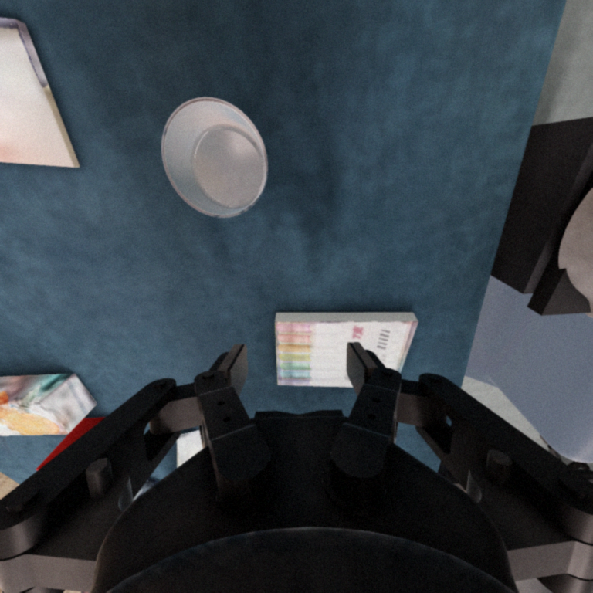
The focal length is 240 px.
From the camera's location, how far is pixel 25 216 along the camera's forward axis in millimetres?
192

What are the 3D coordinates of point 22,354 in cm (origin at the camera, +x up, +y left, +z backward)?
(-6.4, 30.2, -26.4)

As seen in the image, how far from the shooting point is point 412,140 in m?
0.168

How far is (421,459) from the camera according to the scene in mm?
376

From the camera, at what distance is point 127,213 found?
191 millimetres

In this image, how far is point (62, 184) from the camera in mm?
181

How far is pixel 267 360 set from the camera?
271 mm

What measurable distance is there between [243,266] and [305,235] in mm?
61

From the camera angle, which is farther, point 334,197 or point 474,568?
point 334,197

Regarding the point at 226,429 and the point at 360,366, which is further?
the point at 360,366

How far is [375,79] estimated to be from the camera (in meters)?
0.152

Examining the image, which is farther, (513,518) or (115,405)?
(115,405)

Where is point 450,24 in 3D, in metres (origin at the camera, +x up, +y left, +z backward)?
(0.159, -0.090, -0.140)

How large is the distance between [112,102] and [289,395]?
311 millimetres

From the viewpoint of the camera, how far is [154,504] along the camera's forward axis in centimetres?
5.4

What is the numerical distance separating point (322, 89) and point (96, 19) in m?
0.136

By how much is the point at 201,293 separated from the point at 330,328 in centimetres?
12.7
